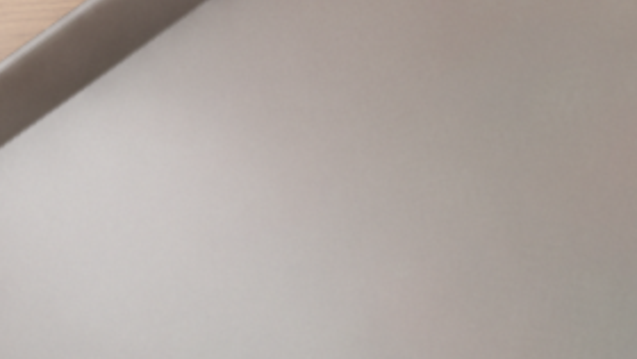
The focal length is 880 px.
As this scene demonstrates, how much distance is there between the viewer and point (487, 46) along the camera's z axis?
0.878ft

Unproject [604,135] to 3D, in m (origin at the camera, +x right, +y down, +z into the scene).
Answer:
(0.083, -0.013, 0.251)

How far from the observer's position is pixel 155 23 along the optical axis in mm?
301

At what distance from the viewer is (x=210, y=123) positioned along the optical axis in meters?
0.291

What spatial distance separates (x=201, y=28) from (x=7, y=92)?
0.216 feet

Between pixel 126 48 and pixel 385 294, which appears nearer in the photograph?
pixel 385 294

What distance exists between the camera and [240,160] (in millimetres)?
285

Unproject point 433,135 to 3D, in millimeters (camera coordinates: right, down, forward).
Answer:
(35, -14, 267)

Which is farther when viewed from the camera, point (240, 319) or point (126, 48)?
point (126, 48)

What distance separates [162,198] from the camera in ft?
0.952

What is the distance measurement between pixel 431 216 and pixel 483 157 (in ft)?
0.078

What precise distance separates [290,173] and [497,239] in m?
0.068

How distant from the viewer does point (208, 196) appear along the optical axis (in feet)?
0.936

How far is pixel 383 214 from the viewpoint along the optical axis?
0.874ft

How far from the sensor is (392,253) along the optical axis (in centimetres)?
26.3

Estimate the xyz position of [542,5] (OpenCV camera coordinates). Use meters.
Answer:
(0.068, -0.053, 0.265)

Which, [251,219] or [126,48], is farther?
[126,48]

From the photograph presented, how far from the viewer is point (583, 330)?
0.791 ft

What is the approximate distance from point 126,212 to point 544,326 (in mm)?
138

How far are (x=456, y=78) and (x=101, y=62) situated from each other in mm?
119

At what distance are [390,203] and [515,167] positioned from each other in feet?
0.129
